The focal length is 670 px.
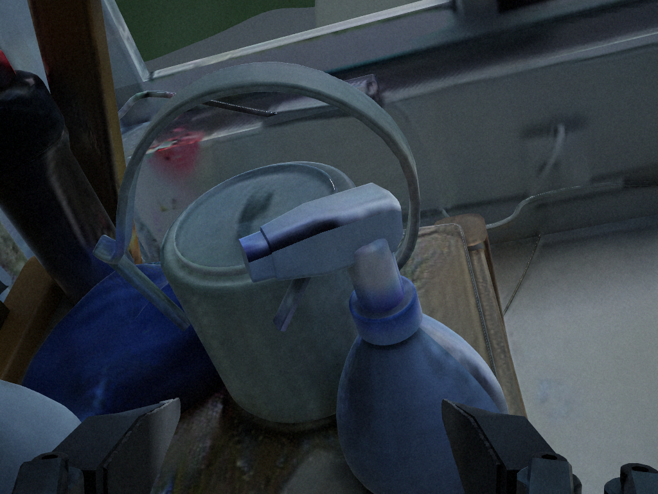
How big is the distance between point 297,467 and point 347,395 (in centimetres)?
8.7

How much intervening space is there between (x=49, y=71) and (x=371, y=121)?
0.337 meters

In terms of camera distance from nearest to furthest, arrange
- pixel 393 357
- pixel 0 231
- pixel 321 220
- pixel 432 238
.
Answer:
pixel 321 220
pixel 393 357
pixel 432 238
pixel 0 231

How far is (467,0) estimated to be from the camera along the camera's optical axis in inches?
37.56

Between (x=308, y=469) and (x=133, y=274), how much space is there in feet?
0.535

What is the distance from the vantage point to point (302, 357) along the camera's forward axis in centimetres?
38.2

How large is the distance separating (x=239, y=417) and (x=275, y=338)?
94 mm

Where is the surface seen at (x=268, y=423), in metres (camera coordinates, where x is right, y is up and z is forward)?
(-0.038, -0.113, 0.426)

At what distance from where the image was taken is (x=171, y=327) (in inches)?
19.17

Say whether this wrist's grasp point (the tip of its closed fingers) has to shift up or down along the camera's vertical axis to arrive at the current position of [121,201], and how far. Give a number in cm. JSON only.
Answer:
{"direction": "up", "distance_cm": 6.7}

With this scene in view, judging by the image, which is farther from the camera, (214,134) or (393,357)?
(214,134)

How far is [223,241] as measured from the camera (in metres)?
0.379

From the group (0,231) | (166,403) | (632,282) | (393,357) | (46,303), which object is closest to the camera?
(166,403)

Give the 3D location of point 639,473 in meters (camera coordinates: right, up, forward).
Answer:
(0.043, -0.031, 0.092)

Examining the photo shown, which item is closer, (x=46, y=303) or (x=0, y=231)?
(x=46, y=303)

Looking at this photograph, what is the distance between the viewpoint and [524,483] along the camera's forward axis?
105 millimetres

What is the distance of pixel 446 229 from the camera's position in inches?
20.79

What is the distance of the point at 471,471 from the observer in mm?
137

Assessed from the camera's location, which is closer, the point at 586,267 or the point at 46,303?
the point at 46,303

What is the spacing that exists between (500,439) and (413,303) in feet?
0.576

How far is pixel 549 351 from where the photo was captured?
881 mm

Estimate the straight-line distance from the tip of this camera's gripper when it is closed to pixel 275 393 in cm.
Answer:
23.3

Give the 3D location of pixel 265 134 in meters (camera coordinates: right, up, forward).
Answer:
(-0.093, 0.165, 0.973)

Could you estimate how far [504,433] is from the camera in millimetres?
130

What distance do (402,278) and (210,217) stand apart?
143 mm

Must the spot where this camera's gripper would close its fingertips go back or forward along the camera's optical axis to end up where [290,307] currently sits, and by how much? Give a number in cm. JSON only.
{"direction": "forward", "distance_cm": 12.3}

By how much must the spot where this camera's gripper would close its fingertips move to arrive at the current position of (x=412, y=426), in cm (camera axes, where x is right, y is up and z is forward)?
(4.4, -4.2, 13.8)
